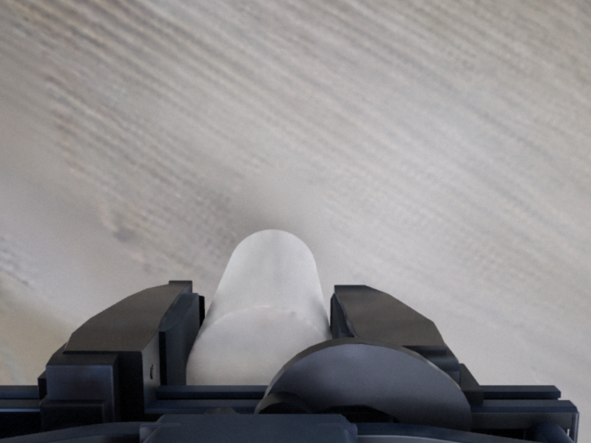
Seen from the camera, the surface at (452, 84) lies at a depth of two hundred thirty-five millimetres.
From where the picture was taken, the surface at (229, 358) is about one hundred seventeen millimetres away.
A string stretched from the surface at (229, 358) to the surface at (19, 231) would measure one hundred fifty-eight millimetres.
